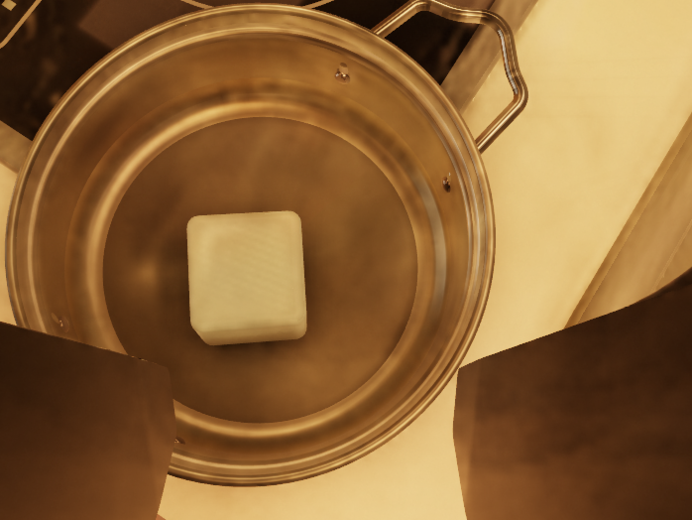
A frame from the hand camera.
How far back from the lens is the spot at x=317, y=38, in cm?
19.0cm

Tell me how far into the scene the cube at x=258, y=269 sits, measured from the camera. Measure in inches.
6.9in

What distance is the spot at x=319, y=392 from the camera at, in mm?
196mm

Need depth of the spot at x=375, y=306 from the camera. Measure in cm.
20.1cm

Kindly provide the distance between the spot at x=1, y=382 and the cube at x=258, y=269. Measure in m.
0.115m

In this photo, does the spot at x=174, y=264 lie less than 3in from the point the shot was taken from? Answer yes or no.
no

